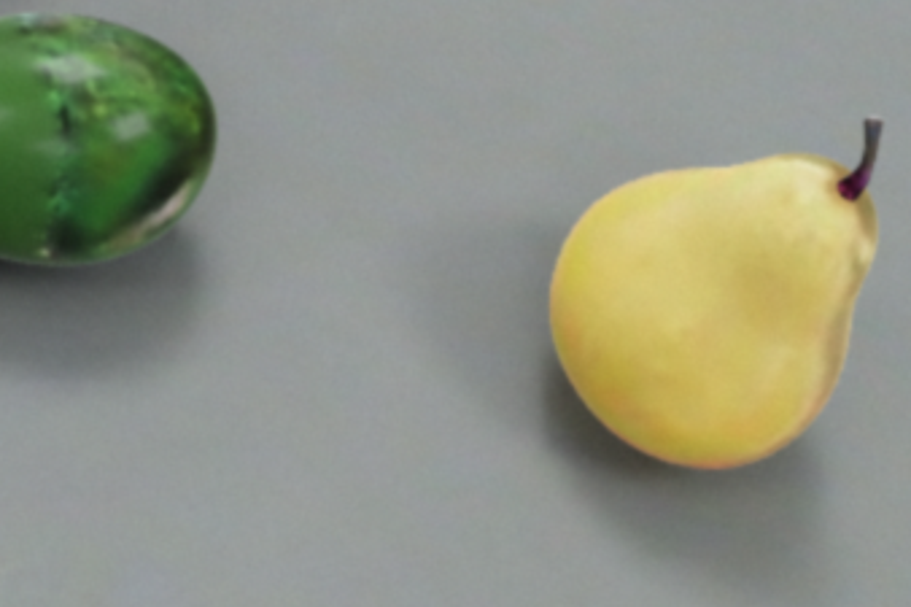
Can the hand, opened 200 mm, get around the yellow pear?
a: No
b: Yes
b

Work out how far the yellow pear is from the camera's viewpoint.
a: 587 mm
b: 326 mm
c: 1059 mm
b

